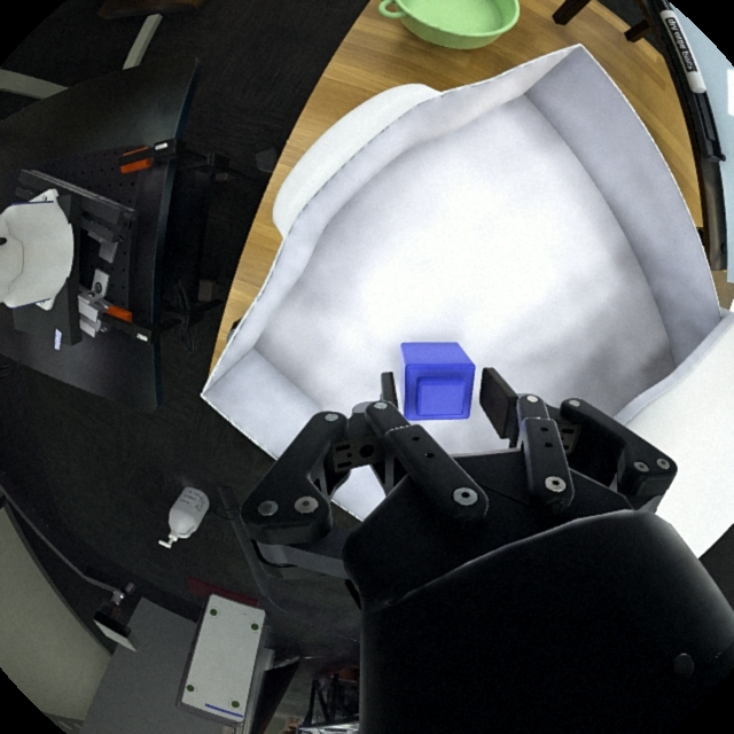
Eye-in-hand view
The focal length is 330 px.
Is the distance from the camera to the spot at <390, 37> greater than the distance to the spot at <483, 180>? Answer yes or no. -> Yes
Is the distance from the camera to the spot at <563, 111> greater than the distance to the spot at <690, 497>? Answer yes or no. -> No
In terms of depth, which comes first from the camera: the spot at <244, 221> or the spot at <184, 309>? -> The spot at <184, 309>, by the look of it.
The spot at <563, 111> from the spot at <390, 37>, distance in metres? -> Somewhere around 0.333 metres.
